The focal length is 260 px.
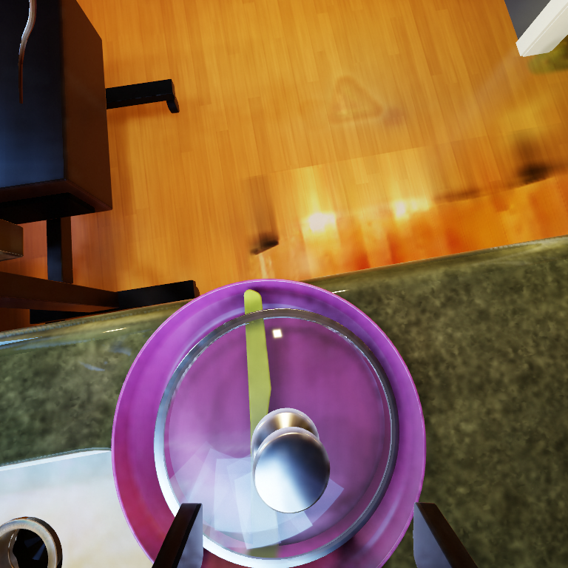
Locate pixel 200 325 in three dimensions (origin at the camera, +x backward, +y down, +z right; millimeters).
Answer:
(-183, 29, -58)

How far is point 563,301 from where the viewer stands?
0.616ft

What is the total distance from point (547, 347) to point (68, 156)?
2.949 ft

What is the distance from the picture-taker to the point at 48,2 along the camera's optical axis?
68.7 cm

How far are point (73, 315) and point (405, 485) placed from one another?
3.915 feet

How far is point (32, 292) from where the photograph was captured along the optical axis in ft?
2.15

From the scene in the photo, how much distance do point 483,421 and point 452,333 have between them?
0.198 ft

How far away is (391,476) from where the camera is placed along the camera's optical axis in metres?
0.16

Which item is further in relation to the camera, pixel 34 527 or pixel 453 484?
pixel 34 527

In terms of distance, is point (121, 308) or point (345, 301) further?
point (121, 308)

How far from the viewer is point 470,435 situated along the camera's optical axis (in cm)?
17.6

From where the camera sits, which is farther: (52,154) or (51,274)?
(51,274)

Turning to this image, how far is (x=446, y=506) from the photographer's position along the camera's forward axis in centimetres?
17.0

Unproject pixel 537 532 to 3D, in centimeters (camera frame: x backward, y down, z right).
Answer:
(-16.7, 15.6, 16.0)

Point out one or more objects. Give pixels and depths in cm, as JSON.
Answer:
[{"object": "glass pot lid", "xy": [312, 458], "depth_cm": 11.8}]

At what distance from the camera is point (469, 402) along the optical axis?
17.9cm

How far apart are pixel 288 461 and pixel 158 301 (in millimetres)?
994

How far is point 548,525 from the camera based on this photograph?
0.548ft
